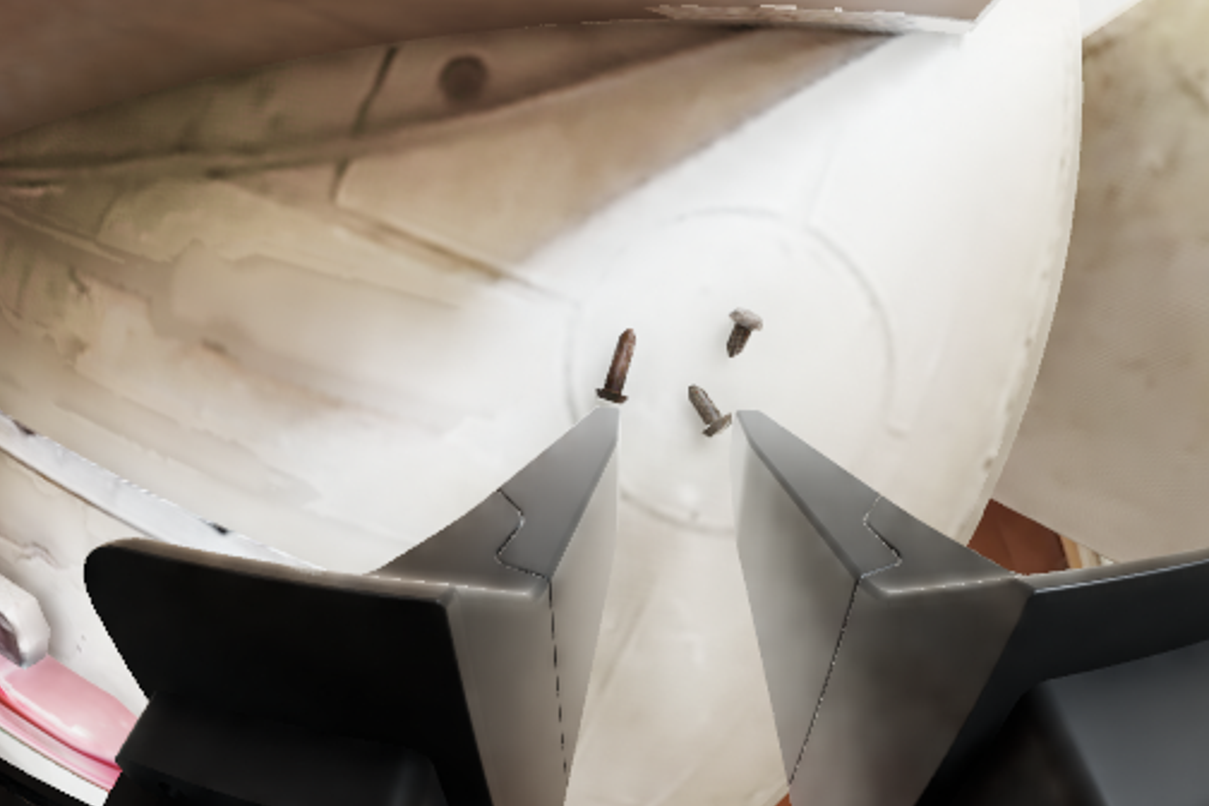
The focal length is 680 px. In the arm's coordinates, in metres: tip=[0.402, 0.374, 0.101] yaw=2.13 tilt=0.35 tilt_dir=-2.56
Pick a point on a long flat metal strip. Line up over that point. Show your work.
Long flat metal strip: at (75, 471)
Going straight down, the gripper lands at: (669, 413)
Gap right in the picture ≈ -0.158 m
Gap up in the picture ≈ -0.024 m
Picture right, in the arm's axes = (cos(yaw), sin(yaw)) = (cos(2.13), sin(2.13)) = (-0.531, 0.848)
Picture up, in the arm's axes = (-sin(yaw), cos(yaw)) = (-0.848, -0.531)
Move = gap right · picture right + gap up · picture up = -0.158 · (-0.531, 0.848) + (-0.024) · (-0.848, -0.531) = (0.104, -0.121) m
Target = tip + move = (0.402, 0.374) + (0.104, -0.121) = (0.506, 0.253) m
Length of the move = √(0.104² + (-0.121)²) = 0.160 m
Already lined up (within 0.02 m)? 0.160 ≥ 0.02, so no
